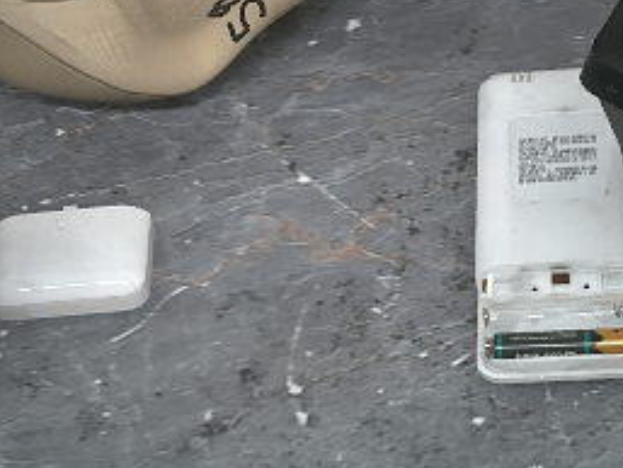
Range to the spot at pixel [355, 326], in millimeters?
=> 914 millimeters.
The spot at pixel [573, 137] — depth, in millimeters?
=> 934 millimeters.
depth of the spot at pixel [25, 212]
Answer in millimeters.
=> 972 millimeters.
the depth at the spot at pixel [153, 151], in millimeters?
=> 985 millimeters.
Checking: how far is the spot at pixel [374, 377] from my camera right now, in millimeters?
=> 897 millimeters.
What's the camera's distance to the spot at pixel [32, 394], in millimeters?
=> 913 millimeters.
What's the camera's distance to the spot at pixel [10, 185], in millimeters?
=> 983 millimeters.
